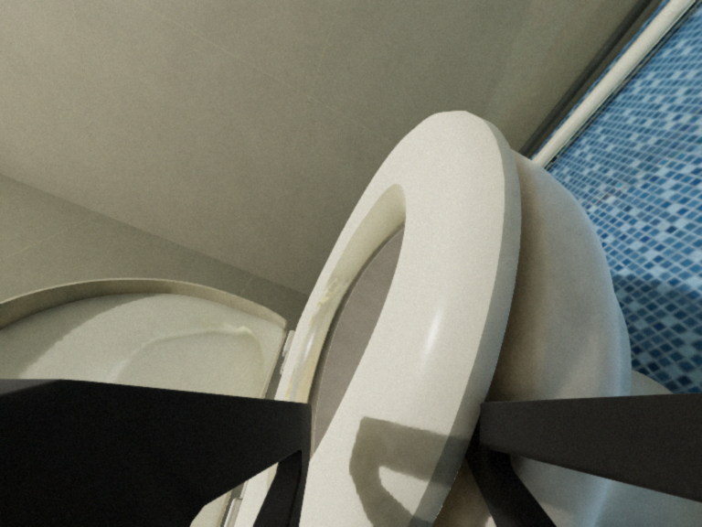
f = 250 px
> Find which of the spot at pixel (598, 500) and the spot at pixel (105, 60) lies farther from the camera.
The spot at pixel (105, 60).
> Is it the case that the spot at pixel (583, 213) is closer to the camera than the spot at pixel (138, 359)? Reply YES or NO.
YES.
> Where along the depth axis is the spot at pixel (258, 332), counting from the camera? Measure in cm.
47.7 cm.
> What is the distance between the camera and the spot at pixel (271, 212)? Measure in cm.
91.0 cm.
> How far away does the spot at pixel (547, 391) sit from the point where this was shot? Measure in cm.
7.7 cm.
